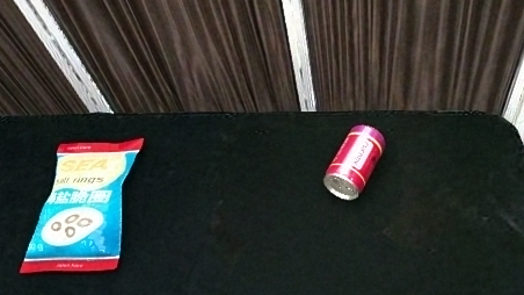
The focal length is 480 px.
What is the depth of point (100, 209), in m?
0.618
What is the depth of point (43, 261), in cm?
60.3
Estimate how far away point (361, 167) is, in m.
0.603
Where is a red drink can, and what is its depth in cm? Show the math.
Pixel: (356, 167)
Endpoints: (336, 195), (373, 127)
Size in pixels = sqrt((373 - 336)**2 + (195 - 127)**2) = 77 px
Real size ~ 10.1 cm
Depth = focal length * real size / size in pixels = 480 * 10.1 / 77 = 63.0 cm
